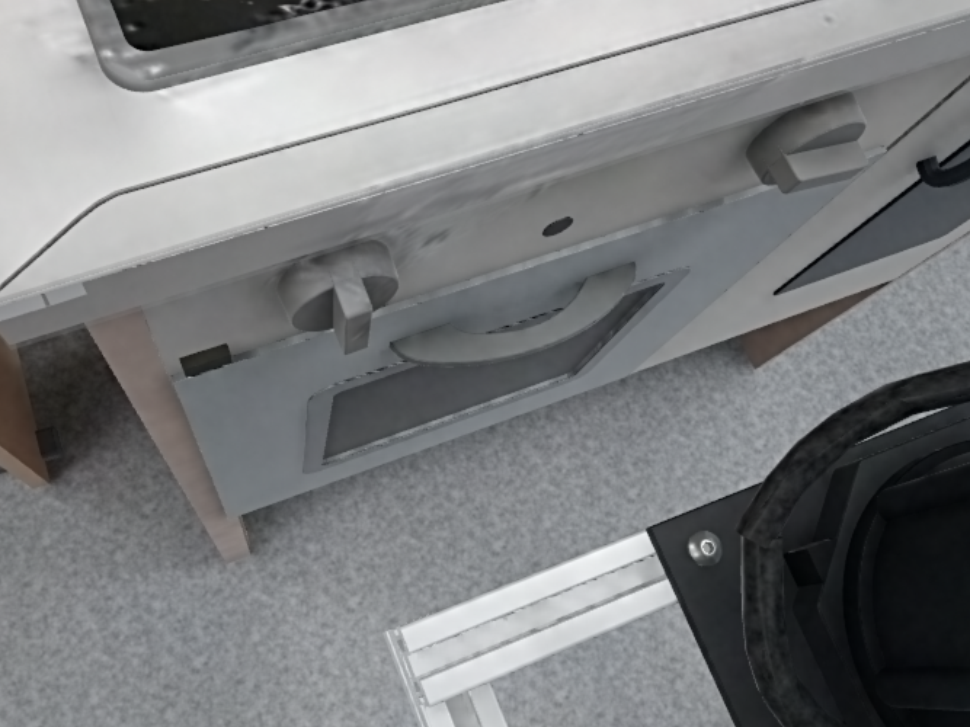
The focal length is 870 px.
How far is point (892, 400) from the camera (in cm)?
15.5
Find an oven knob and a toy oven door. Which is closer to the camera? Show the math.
Oven knob: pixel (357, 274), depth ≈ 27.2 cm
Toy oven door: pixel (467, 380), depth ≈ 51.1 cm
Depths: 27.2 < 51.1
Closer: oven knob
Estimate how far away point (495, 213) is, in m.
0.30
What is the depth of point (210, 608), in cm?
85.7
